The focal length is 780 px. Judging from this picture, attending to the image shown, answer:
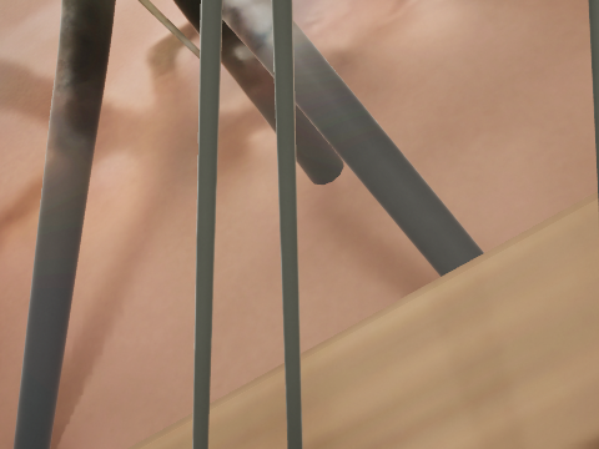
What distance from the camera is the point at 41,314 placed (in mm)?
612

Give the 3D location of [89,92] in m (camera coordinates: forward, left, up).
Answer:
(0.515, 0.137, 0.086)

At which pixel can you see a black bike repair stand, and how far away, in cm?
[74, 49], 49.6 cm

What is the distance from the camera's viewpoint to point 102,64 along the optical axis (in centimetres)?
51.0

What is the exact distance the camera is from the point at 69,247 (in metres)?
0.582

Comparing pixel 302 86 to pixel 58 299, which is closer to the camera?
pixel 302 86

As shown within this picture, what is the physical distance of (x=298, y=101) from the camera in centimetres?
47.8

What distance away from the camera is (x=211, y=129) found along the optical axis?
7.5cm

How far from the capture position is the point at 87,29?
0.490 meters

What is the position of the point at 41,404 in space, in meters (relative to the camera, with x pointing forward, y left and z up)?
(0.665, 0.216, -0.151)

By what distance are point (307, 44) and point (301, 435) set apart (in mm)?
397

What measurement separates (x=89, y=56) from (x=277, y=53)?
0.454 metres

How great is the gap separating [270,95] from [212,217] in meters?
0.512

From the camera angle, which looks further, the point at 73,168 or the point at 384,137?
the point at 73,168

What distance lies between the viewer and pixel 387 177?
1.573ft

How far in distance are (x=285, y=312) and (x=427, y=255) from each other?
0.416 m

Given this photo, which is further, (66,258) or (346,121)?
(66,258)

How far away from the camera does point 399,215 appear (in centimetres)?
48.8
